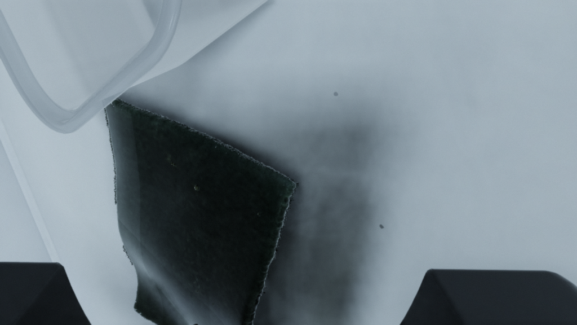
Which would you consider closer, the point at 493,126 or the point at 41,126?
the point at 493,126

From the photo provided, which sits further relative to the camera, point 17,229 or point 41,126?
point 17,229

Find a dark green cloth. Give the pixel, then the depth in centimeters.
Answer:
(228,219), 15.4 centimeters

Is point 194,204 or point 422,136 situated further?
point 194,204

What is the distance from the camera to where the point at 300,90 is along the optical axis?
0.125 meters

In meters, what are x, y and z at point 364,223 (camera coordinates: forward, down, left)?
(0.128, 0.020, -0.025)

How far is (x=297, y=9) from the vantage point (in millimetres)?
115

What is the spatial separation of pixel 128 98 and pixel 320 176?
4.52 inches

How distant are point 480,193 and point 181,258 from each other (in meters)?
0.131

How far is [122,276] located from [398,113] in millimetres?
254

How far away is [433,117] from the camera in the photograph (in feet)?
0.333

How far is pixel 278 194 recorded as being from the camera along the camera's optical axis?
0.137 meters

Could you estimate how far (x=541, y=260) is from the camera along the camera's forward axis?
97mm

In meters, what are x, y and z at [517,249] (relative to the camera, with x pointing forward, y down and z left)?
(0.100, 0.022, -0.059)

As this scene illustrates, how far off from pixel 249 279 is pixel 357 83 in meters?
0.082

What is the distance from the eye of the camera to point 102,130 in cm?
22.3

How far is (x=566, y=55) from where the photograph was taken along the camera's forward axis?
0.080 metres

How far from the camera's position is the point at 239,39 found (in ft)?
0.439
